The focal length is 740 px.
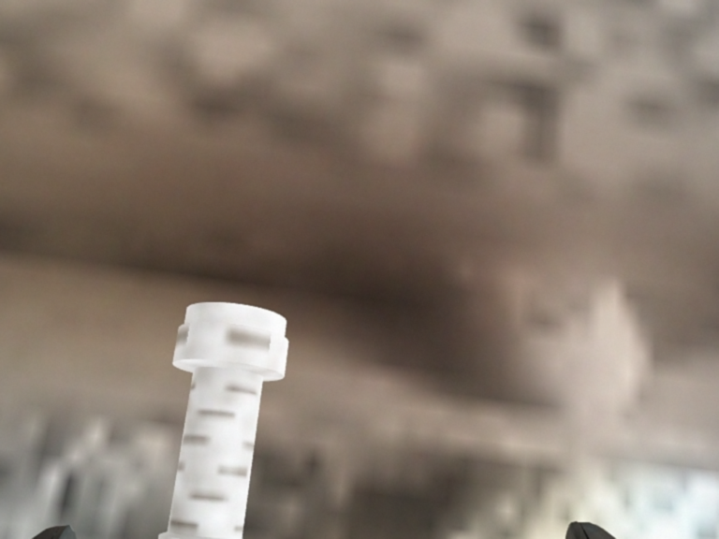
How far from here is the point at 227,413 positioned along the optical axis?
0.12 meters

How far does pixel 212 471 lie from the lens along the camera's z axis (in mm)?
113

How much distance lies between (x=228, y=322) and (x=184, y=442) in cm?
2.0

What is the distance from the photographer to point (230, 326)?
0.382ft

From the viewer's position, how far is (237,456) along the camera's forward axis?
0.12m

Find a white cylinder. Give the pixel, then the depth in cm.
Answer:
(254, 342), 11.7 cm

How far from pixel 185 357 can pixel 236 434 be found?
1.5 cm

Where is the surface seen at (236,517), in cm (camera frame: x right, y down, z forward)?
(-1.9, 3.8, 11.4)

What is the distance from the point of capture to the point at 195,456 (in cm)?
11.4

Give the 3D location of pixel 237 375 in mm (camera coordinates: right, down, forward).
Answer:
(-20, 17, 118)

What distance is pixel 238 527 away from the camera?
11.4cm

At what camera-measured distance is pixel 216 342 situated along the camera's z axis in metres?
0.12

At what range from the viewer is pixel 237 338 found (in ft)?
0.38
